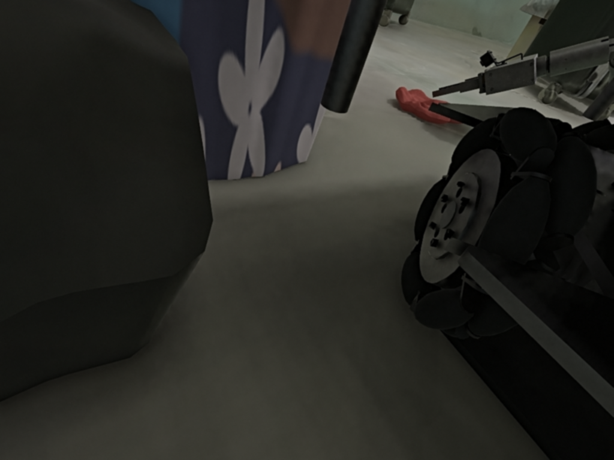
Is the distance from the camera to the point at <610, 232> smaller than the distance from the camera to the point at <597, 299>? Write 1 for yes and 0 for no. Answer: 0
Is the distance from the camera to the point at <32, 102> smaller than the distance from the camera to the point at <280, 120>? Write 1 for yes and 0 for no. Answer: 1
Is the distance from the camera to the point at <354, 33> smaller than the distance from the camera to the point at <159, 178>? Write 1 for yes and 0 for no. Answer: 0
